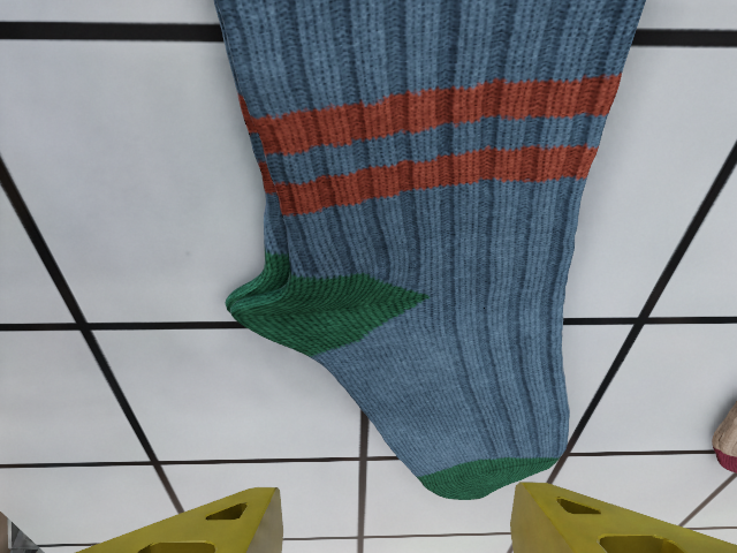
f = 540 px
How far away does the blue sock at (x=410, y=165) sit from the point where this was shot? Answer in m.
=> ~0.135 m
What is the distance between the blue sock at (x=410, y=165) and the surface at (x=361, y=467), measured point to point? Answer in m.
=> ~0.181 m
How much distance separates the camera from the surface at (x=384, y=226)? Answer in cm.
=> ~14.8 cm
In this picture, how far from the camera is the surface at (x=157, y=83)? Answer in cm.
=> ~12.9 cm
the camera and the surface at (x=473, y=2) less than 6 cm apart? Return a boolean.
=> false
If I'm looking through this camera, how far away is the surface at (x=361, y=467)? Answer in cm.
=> ~26.8 cm
